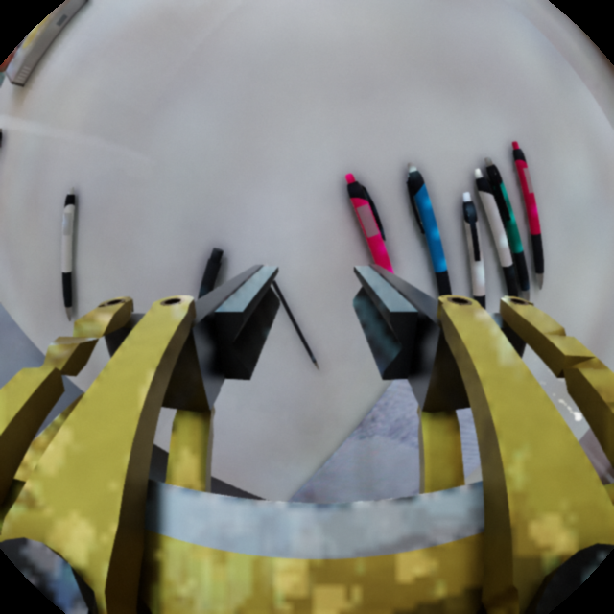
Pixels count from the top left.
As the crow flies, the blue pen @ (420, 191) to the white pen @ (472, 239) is 55mm.
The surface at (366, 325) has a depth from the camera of 98mm.
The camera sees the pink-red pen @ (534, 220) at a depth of 166mm.
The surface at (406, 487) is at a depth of 273mm.
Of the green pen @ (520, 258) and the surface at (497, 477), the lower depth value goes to the surface at (497, 477).
